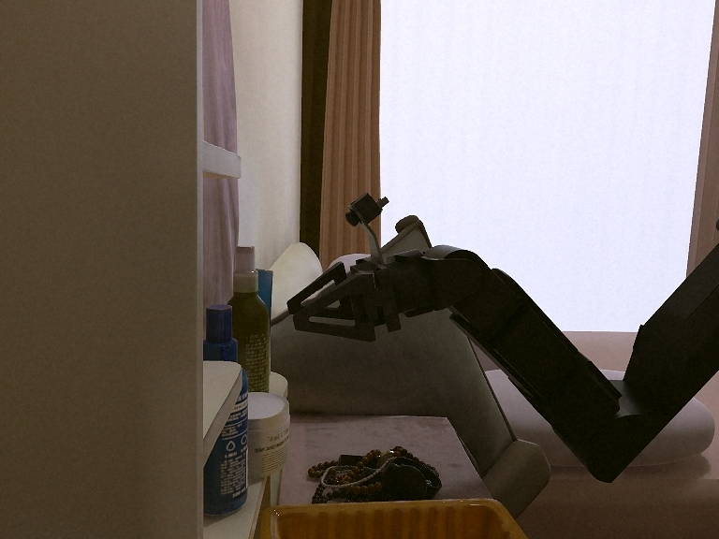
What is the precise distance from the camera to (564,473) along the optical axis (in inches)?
46.02

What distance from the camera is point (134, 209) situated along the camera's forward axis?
0.201m

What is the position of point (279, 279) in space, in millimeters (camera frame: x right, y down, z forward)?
(-190, 23, 1280)

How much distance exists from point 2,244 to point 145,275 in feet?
0.174

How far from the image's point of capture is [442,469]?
66.5cm

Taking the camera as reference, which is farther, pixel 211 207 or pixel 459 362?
pixel 459 362

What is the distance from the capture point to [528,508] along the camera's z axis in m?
1.108

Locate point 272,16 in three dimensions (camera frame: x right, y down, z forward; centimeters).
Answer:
(-24.4, -71.3, 152.2)

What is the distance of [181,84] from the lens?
0.196 metres

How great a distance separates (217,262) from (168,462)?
0.432m

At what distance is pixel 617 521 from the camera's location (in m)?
1.122

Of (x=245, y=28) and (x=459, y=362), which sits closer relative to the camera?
(x=459, y=362)

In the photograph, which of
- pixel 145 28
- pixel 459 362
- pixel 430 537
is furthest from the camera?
pixel 459 362

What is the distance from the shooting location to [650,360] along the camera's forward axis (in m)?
0.697

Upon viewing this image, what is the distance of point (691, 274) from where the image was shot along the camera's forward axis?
0.678 metres

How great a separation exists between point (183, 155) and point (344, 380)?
2.071ft

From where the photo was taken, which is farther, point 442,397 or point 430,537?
point 442,397

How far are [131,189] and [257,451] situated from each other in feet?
0.973

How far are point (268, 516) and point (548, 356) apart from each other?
355 millimetres

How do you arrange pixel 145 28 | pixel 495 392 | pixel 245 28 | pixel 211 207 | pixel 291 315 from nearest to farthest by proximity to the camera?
1. pixel 145 28
2. pixel 211 207
3. pixel 291 315
4. pixel 245 28
5. pixel 495 392

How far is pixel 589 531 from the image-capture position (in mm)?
1122

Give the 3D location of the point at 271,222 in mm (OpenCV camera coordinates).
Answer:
(-260, -139, 1589)

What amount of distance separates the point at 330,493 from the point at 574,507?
0.752 m
